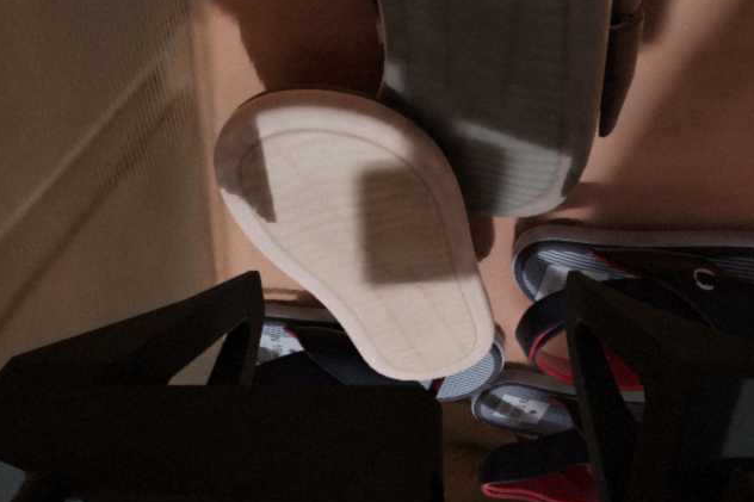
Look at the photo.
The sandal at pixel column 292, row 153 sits 0.179 metres from the camera.
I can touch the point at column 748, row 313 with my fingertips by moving 0.113 metres right, 0.031 metres down and 0.031 metres forward.
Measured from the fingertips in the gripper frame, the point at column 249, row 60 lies 0.056 metres left, 0.045 metres up and 0.069 metres forward.
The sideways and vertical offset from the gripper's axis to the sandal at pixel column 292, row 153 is 0.033 metres left and 0.033 metres up.
